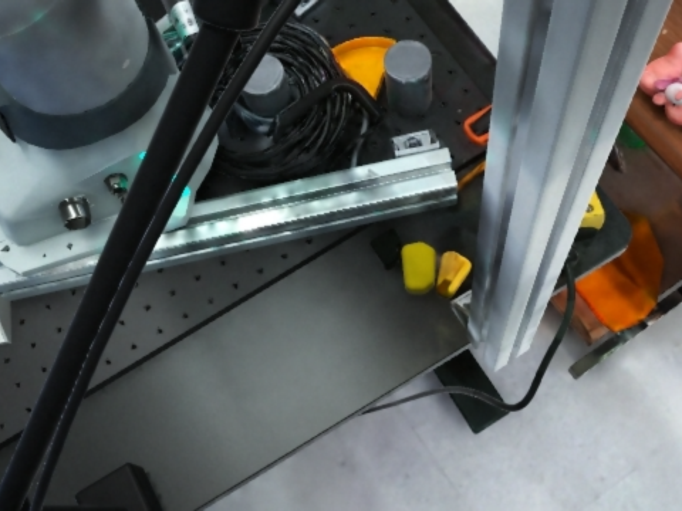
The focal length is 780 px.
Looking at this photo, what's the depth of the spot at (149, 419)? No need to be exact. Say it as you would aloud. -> sixty-seven centimetres
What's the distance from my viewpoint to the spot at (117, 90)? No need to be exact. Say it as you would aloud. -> fifty-five centimetres
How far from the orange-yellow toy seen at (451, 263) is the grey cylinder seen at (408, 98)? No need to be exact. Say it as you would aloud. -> sixteen centimetres
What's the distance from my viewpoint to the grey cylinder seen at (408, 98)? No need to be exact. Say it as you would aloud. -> seventy centimetres
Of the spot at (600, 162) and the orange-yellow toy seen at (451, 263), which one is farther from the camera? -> the orange-yellow toy seen at (451, 263)
